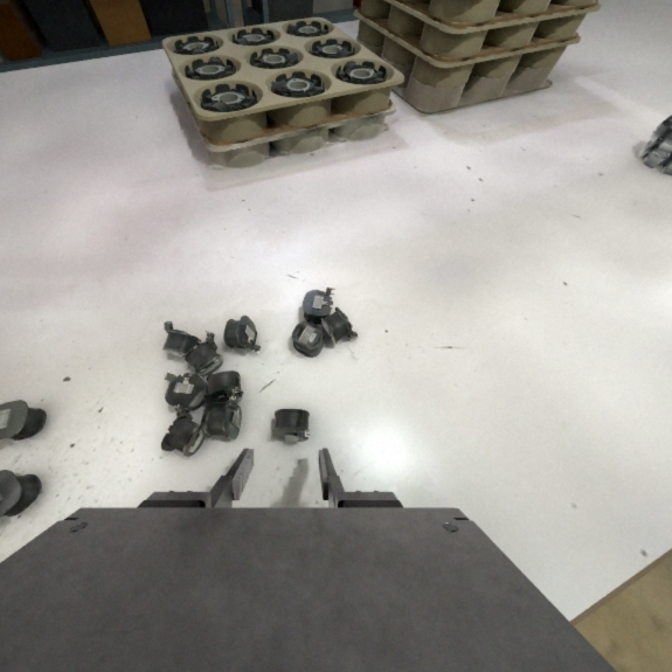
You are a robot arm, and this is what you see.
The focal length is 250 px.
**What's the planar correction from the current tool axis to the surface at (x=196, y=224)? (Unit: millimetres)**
left 140 mm; up 253 mm

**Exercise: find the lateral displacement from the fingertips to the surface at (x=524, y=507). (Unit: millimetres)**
right 197 mm

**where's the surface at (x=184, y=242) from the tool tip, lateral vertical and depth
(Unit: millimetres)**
left 151 mm; up 222 mm; forward 173 mm

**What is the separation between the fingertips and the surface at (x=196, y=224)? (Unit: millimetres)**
345 mm

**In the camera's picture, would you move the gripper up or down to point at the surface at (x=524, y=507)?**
down

